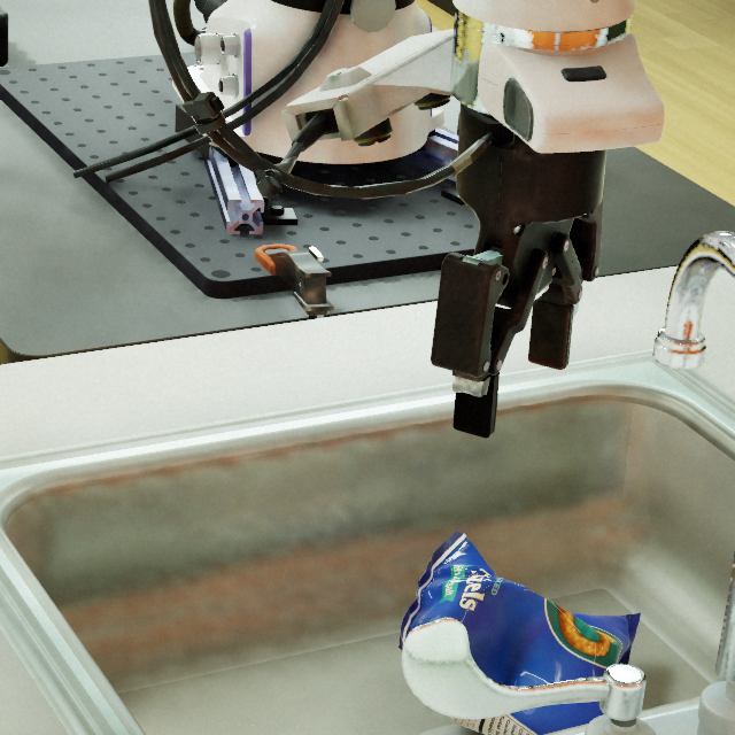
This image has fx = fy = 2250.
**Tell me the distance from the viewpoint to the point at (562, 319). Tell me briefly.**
121 cm, roughly.

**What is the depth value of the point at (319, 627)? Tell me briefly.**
Roughly 128 cm from the viewpoint.

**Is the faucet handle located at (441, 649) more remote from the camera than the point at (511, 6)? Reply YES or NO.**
NO.

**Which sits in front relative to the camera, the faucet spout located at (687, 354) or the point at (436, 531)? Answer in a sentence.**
The faucet spout located at (687, 354) is in front.

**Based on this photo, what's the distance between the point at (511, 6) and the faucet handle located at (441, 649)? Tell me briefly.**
Looks like 33 cm.

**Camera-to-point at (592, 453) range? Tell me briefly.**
135 cm, roughly.

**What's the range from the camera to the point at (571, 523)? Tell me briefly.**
Somewhere near 136 cm.

